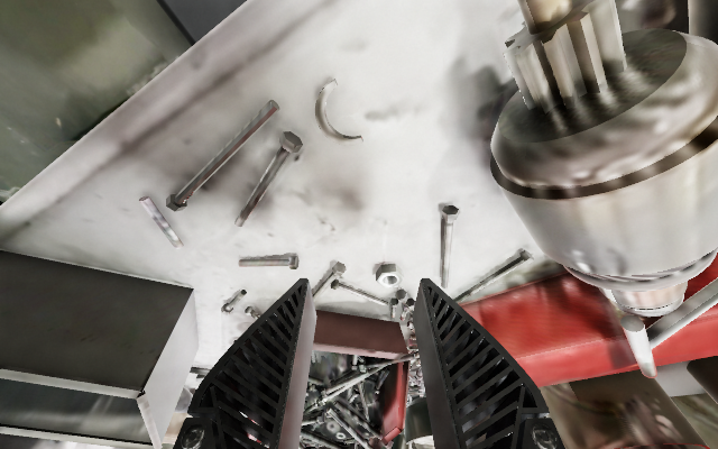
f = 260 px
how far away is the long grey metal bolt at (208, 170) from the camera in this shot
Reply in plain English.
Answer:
I'd estimate 117 mm.
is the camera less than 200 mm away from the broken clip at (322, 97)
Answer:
Yes.
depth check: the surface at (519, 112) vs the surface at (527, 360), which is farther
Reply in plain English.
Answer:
The surface at (527, 360) sits farther back.
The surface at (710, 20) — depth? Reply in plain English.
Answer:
69 mm.
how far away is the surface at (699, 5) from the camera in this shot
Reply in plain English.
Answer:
70 mm or so.
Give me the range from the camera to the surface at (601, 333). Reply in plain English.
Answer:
Its depth is about 143 mm.
